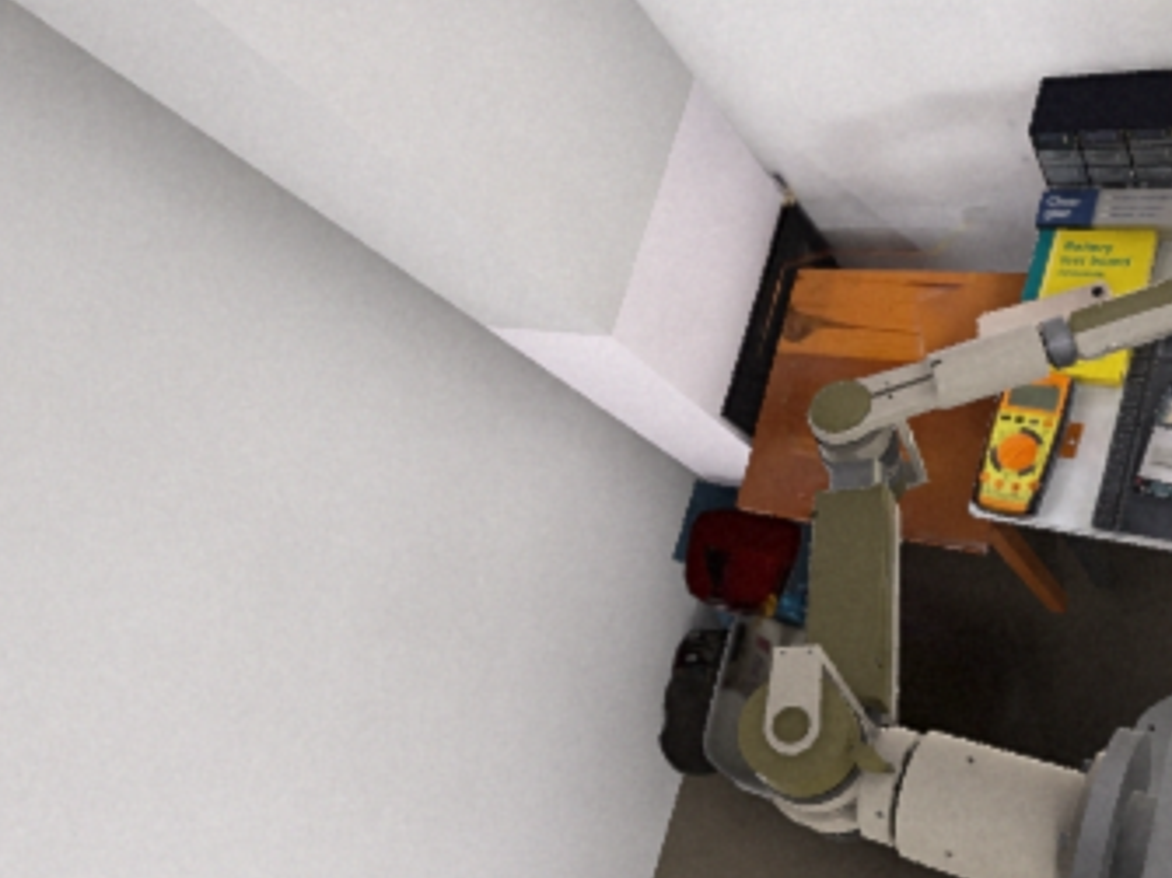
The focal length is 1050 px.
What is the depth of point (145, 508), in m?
1.185
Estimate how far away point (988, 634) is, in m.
2.047
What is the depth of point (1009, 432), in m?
1.294
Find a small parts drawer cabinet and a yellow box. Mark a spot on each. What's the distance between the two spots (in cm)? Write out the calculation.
Small parts drawer cabinet: pixel (1156, 120), depth ≈ 120.2 cm
Yellow box: pixel (1061, 264), depth ≈ 133.9 cm
Gap in the image plane ≈ 14.4 cm
Depth gap = 133.9 − 120.2 = 13.7 cm
Distance = √(gap in the image plane² + depth gap²) = √(14.4² + 13.7²) = 19.9 cm
